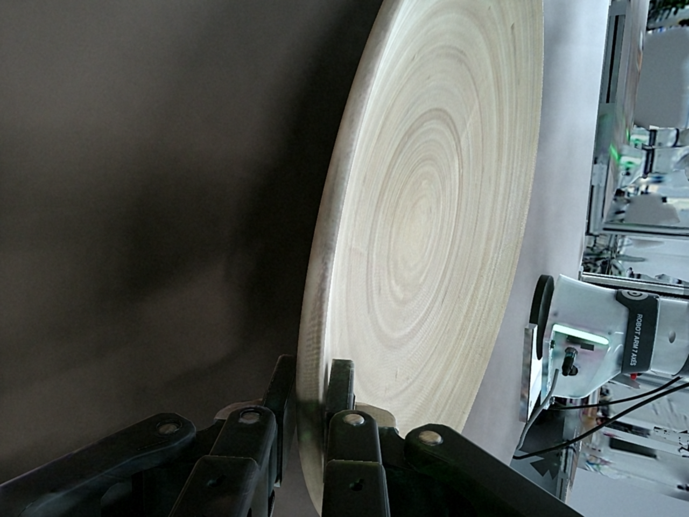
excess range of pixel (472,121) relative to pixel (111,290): 15.9cm
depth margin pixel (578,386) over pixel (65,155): 63.4cm
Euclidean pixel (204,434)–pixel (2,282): 5.9cm
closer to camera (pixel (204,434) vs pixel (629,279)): pixel (204,434)
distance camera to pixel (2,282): 11.0cm
